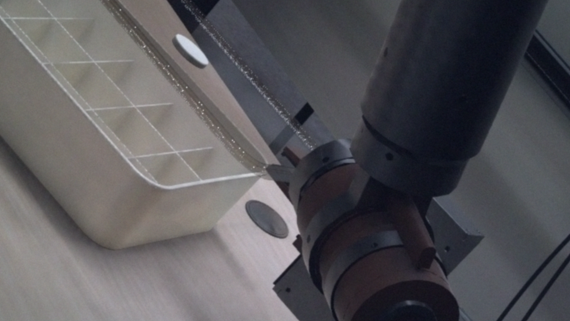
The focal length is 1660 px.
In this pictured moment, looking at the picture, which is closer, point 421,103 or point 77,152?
point 421,103

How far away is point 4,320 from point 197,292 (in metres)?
0.239

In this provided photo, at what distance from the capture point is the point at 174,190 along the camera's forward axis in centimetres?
132.2

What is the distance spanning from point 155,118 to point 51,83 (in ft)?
0.611

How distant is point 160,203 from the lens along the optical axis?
132.4 centimetres

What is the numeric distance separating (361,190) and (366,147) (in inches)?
1.26

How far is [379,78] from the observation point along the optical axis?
36.07 inches

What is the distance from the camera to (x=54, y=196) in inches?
52.86

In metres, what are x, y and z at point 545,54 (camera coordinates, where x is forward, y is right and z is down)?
(2.087, 0.326, -0.133)

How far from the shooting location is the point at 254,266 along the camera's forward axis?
1.475 m

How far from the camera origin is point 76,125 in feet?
4.334

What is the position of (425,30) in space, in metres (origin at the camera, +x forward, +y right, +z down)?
(0.884, 0.074, -0.069)

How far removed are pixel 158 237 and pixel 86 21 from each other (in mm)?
250

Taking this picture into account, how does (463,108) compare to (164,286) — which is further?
(164,286)

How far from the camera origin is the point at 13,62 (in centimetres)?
134.8

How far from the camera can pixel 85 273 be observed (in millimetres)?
1290

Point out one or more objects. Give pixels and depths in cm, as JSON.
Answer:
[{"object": "cable grommet", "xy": [267, 219], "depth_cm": 155.7}]

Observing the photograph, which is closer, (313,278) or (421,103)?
(421,103)
